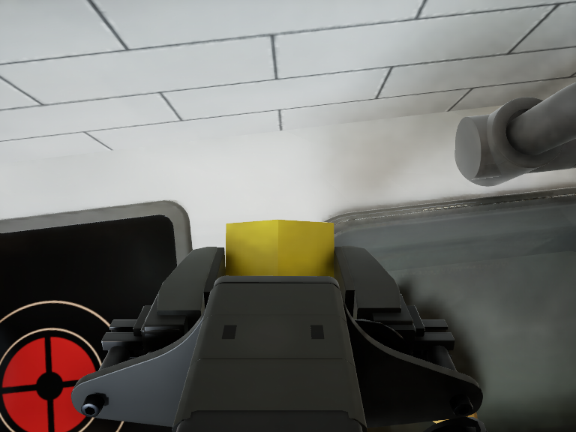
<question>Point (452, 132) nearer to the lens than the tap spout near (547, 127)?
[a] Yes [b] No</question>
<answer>[b]</answer>
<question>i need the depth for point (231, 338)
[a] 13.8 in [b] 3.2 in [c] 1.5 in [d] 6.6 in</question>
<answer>[b]</answer>
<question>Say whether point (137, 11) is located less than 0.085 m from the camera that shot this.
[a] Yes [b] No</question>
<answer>[b]</answer>
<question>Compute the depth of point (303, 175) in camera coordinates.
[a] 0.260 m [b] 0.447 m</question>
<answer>[a]</answer>
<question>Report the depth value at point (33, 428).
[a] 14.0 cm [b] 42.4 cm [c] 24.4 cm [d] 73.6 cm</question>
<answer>[c]</answer>
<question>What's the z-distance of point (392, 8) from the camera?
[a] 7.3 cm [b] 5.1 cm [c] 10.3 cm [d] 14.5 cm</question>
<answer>[d]</answer>
